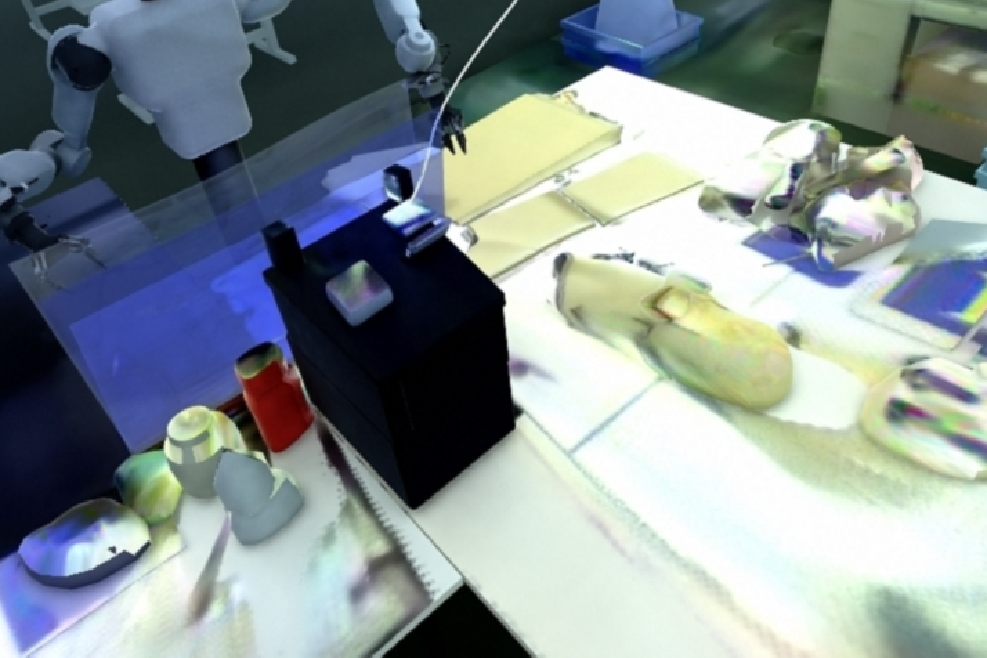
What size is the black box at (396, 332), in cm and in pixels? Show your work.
Real size ≈ 48.5 cm
Edges: (327, 235), (483, 454)
Apparent size = √((483 − 327)² + (454 − 235)²) = 269 px
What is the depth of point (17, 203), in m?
1.568
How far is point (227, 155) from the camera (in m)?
1.929
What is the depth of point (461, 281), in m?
1.201
